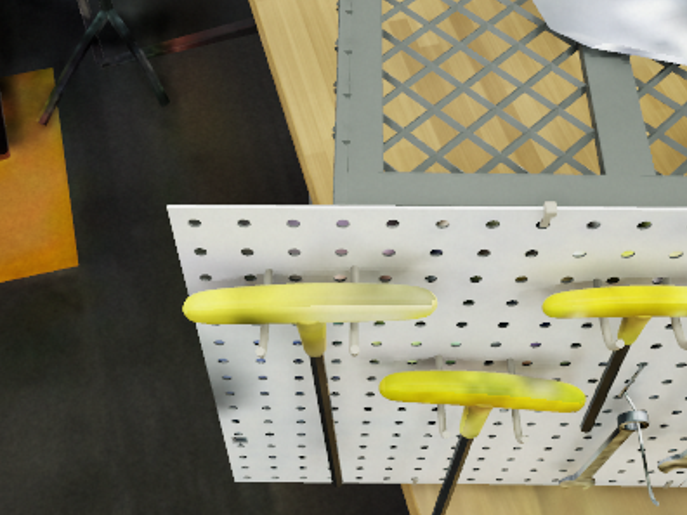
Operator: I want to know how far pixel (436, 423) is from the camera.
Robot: 0.626 m
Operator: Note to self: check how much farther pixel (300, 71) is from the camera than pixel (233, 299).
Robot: 0.614 m
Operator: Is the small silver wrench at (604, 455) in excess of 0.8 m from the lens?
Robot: no
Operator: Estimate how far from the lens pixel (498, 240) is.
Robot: 0.428 m
